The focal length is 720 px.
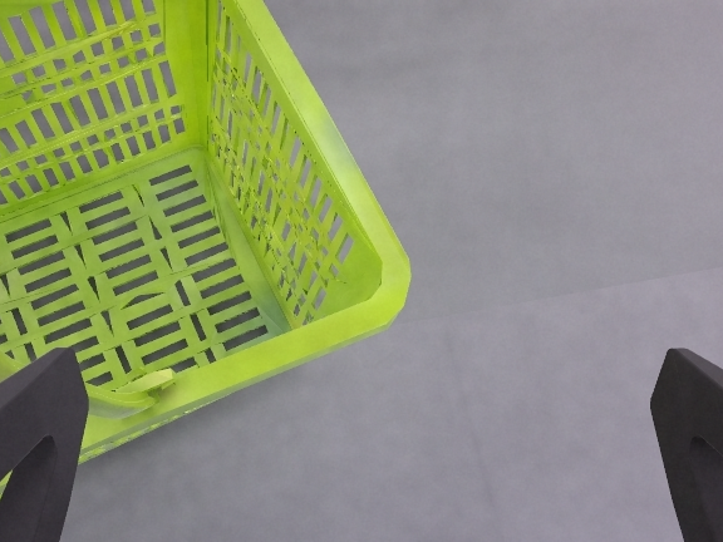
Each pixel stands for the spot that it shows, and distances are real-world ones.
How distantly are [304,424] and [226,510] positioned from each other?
7.4 centimetres

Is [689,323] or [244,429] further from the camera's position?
[689,323]

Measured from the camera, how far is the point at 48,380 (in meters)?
0.110

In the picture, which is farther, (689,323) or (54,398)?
(689,323)

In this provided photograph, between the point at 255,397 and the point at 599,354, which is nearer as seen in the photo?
the point at 255,397

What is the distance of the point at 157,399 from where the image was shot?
29.9cm

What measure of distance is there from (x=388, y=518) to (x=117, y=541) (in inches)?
6.77

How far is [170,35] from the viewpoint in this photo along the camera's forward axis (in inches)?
17.72

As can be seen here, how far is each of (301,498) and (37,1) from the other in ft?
1.096

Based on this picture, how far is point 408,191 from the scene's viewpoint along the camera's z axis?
565 mm

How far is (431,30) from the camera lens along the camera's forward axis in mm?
625

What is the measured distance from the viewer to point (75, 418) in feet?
0.398

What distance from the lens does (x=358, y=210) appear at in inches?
13.68

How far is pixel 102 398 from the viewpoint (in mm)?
239

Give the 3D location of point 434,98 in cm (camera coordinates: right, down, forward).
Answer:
(6.1, -14.3, 60.0)

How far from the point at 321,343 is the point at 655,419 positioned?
0.676ft

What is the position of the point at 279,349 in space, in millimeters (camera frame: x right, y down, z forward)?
(-36, 34, 317)

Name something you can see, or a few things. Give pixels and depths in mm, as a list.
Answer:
- green basket (379, 262): 340 mm
